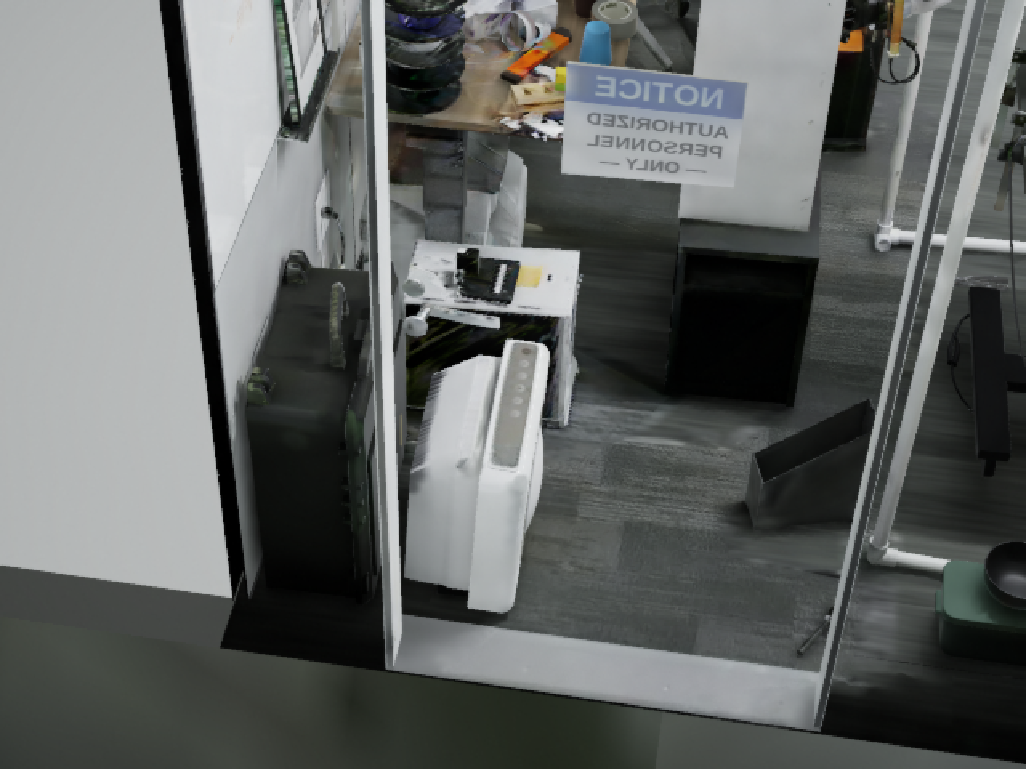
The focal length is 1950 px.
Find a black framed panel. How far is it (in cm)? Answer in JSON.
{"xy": [308, 26], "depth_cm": 396.8}
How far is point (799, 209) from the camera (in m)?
4.369
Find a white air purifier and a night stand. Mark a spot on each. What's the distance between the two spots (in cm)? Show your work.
White air purifier: at (489, 399), depth ≈ 406.6 cm
Night stand: at (710, 340), depth ≈ 457.9 cm
Gap in the image plane ≈ 53.0 cm
Depth gap = 457.9 − 406.6 = 51.3 cm
Straight-line distance = √(gap in the image plane² + depth gap²) = √(53.0² + 51.3²) = 73.8 cm
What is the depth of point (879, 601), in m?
4.278
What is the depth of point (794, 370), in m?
4.604
